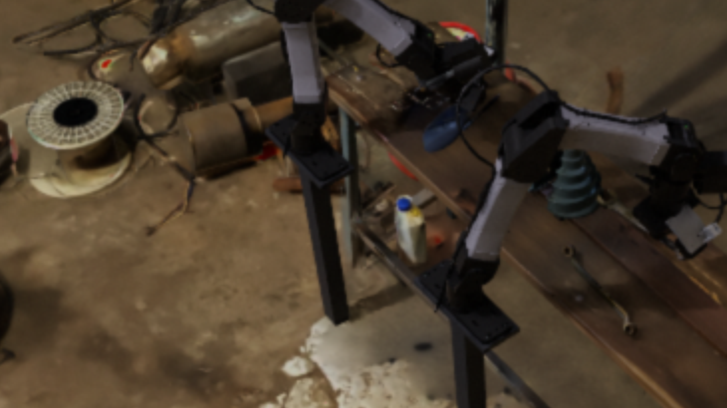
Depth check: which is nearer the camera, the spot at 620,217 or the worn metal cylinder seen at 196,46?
spot at 620,217
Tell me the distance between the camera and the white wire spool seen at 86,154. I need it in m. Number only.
3.35
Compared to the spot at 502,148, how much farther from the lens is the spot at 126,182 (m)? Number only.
1.31
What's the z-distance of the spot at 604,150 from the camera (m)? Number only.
2.08
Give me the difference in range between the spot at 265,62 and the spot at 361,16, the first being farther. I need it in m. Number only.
1.08
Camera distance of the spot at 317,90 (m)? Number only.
2.54
